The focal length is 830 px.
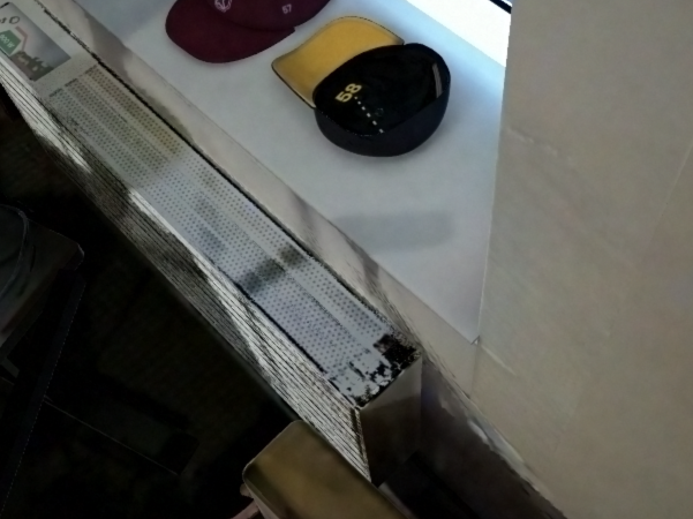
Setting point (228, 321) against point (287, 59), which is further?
point (228, 321)

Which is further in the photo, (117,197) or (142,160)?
(117,197)

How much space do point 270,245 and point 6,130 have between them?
1236 mm

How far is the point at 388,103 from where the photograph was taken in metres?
1.117

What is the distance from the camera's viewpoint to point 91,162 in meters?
1.456

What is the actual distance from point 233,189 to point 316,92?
0.806 ft

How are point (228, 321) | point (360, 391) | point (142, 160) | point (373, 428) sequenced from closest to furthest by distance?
point (360, 391) < point (373, 428) < point (142, 160) < point (228, 321)

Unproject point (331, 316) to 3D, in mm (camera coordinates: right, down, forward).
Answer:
(-21, 81, 1166)

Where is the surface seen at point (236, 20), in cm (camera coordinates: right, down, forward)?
(-15.9, -34.7, 119.6)

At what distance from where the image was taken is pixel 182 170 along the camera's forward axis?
4.296 feet

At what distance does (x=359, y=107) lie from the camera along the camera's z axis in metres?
1.114

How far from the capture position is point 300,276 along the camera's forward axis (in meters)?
1.201

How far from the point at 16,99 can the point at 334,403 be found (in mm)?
969

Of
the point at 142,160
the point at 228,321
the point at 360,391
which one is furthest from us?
the point at 228,321

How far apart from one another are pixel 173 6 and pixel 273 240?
15.11 inches

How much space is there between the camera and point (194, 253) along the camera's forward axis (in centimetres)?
126.3

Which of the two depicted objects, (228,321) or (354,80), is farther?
(228,321)

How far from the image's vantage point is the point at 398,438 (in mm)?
1350

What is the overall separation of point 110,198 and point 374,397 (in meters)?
0.754

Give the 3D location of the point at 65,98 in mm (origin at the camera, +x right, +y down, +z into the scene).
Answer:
(-477, -273, 1400)

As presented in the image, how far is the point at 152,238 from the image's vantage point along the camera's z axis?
4.923 feet

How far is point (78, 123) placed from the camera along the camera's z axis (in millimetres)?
1370

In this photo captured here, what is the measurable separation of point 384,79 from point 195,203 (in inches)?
13.96
